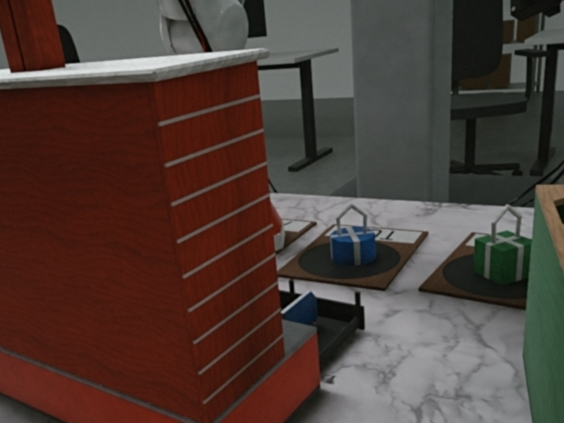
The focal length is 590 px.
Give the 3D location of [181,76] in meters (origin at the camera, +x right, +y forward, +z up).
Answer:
(-0.045, 0.265, 0.059)

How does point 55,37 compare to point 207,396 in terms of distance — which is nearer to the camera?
point 207,396

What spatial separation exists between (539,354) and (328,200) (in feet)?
1.69

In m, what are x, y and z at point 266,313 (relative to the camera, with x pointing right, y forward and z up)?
(-0.009, 0.342, -0.060)

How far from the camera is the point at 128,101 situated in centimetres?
26.2

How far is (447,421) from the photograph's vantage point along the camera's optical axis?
0.37m

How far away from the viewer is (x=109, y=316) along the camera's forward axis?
0.32 meters

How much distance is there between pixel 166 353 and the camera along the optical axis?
0.996 feet

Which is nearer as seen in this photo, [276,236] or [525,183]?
[276,236]

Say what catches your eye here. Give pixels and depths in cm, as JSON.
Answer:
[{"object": "white lid", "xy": [28, 54], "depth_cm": 34.0}, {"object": "tom mat", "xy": [316, 255], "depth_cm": 64.0}, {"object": "green present", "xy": [491, 251], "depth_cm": 53.8}, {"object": "kim mat", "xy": [510, 295], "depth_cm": 51.5}, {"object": "blue present", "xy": [348, 242], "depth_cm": 59.8}]

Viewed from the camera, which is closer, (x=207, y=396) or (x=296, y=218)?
(x=207, y=396)

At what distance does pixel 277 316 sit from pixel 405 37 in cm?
61.0

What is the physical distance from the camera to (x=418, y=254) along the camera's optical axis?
63.0cm

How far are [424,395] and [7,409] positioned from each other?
0.30m

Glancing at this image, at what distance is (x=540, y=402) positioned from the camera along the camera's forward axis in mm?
331

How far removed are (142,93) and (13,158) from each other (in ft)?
0.37

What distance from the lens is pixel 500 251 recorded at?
1.729 ft

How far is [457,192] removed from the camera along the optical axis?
3.709 feet
